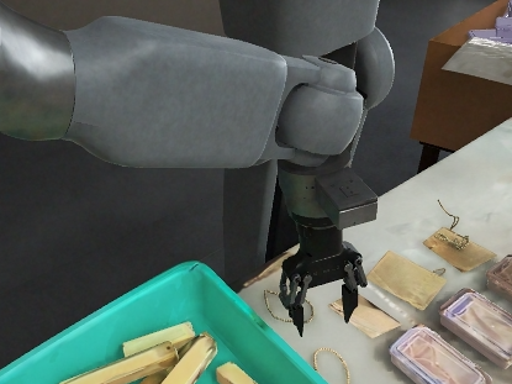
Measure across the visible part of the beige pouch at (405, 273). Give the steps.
True span ~ 9.8 cm
Edges: (380, 259), (437, 292)
Span in pixels = sqrt((437 - 380)**2 + (292 - 259)**2) = 66 px
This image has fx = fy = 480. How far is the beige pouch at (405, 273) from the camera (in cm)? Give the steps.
Depth = focal length * true span / span in pixels = 480 * 9.8 / 66 = 71.3 cm
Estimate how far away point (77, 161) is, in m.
2.328
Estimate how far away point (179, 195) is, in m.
2.071
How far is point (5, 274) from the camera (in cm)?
178.6
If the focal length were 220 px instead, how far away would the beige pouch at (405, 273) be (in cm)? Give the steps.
Depth = focal length * true span / span in pixels = 220 * 9.8 / 66 = 32.7 cm
